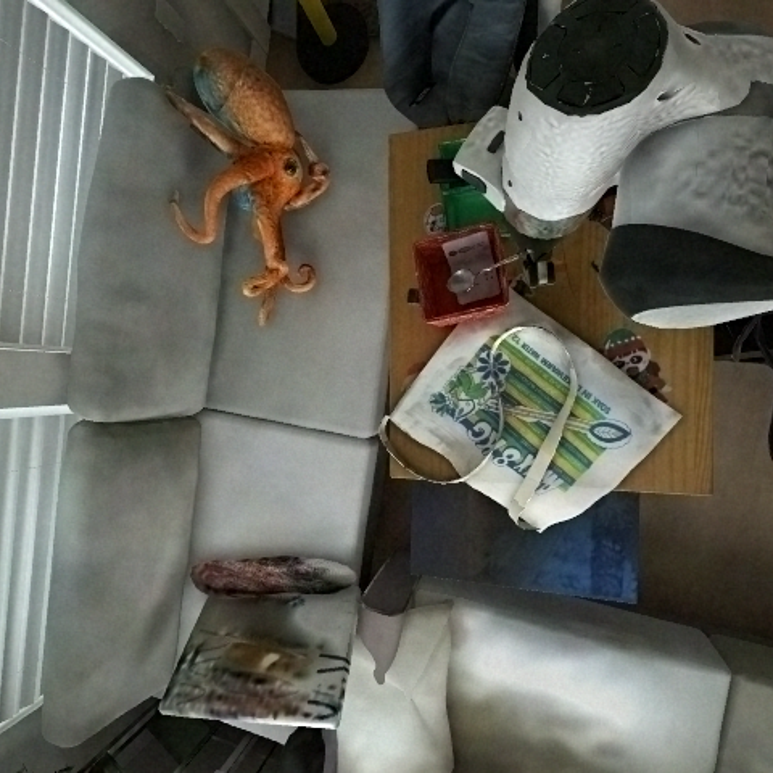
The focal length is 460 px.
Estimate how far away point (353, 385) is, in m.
1.38
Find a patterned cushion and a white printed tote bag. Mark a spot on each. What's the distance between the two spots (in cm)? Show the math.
Patterned cushion: at (300, 640), depth ~ 125.3 cm
White printed tote bag: at (585, 456), depth ~ 72.0 cm
Offset across the image ~ 80.9 cm
Depth offset = 125.3 - 72.0 = 53.3 cm
Total distance = sqrt(offset across the image**2 + depth offset**2) = sqrt(80.9**2 + 53.3**2) = 96.9 cm
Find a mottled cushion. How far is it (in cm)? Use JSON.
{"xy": [261, 570], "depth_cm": 140.0}
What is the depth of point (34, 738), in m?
1.35
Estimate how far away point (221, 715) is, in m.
1.16
